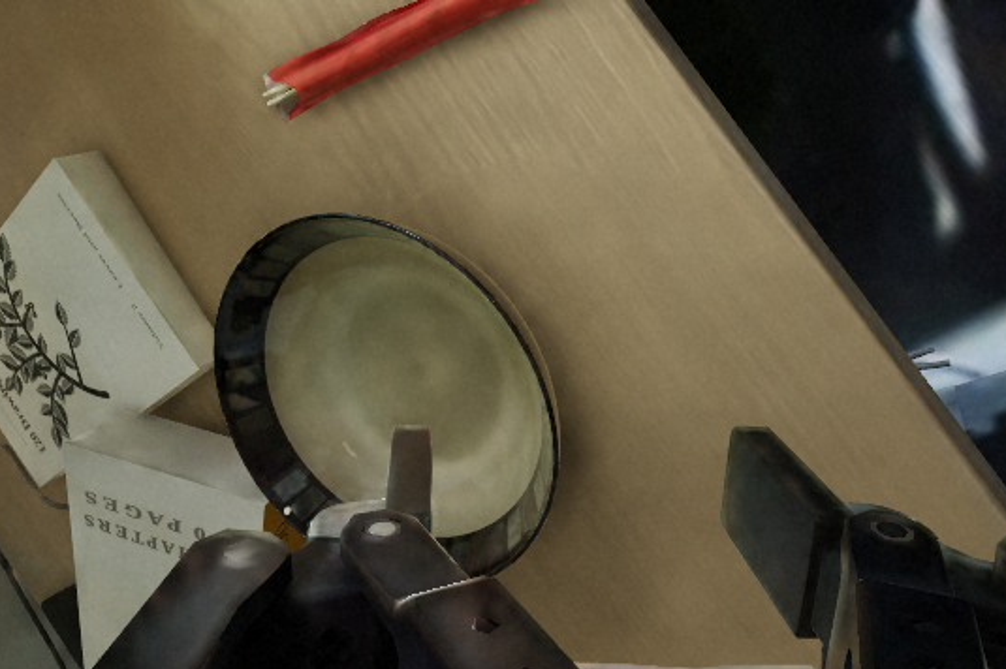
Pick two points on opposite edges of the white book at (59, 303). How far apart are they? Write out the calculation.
Real span ≈ 14.8 cm
Edges: (4, 221), (129, 409)
Span in pixels = √((129 - 4)² + (409 - 221)²) = 226 px
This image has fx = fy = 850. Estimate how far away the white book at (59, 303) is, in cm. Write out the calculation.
Depth = focal length × real span / span in pixels = 850 × 14.8 / 226 = 55.7 cm
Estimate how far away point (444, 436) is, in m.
0.47
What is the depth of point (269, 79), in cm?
45.4
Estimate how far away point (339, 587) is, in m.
0.11
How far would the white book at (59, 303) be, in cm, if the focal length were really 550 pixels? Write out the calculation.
Depth = focal length × real span / span in pixels = 550 × 14.8 / 226 = 36.0 cm
